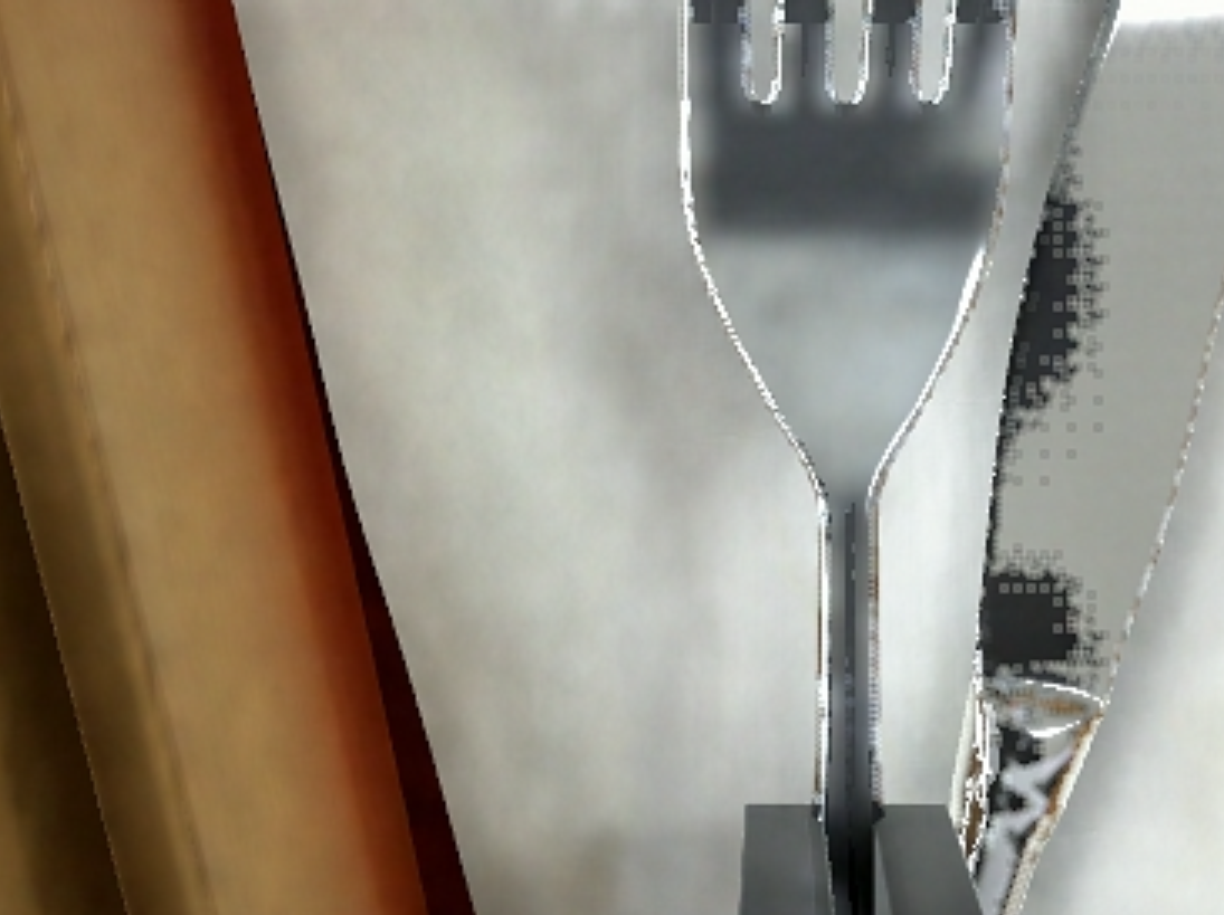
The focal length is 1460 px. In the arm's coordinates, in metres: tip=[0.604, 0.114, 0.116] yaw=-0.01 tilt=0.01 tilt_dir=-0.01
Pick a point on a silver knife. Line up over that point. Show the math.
Silver knife: at (1155, 212)
Spot straight below the gripper: (830, 804)
Offset right in the image ≈ 0.031 m
Offset up in the image ≈ 0.063 m
Image right, in the arm's axes = (cos(yaw), sin(yaw)) = (cos(-0.01), sin(-0.01)) = (1.000, -0.010)
Image up, in the arm's axes = (-sin(yaw), cos(yaw)) = (0.010, 1.000)
Move = offset right × image right + offset up × image up = 0.031 × (1.000, -0.010) + 0.063 × (0.010, 1.000) = (0.032, 0.063) m
Target = tip + move = (0.604, 0.114) + (0.032, 0.063) = (0.636, 0.177) m
Length of the move = √(0.032² + 0.063²) = 0.071 m
Already lined up (within 0.02 m)? 0.071 ≥ 0.02, so no
